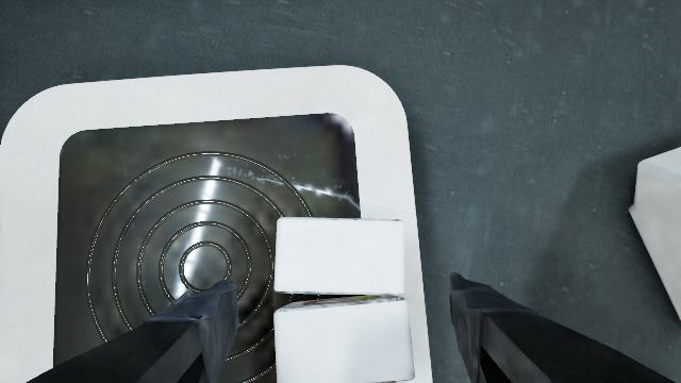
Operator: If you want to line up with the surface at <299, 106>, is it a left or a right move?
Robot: left
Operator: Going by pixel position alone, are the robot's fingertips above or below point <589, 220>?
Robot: Below
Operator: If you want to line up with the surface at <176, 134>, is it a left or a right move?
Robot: left
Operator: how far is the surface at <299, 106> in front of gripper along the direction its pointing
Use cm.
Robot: 6.1
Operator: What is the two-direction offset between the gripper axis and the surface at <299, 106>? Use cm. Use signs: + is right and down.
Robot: -1.6, -3.7
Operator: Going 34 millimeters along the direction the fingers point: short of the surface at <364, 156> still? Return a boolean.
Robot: True
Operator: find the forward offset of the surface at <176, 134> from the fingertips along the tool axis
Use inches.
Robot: 2.2
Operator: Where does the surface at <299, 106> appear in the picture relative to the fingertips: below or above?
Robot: Above
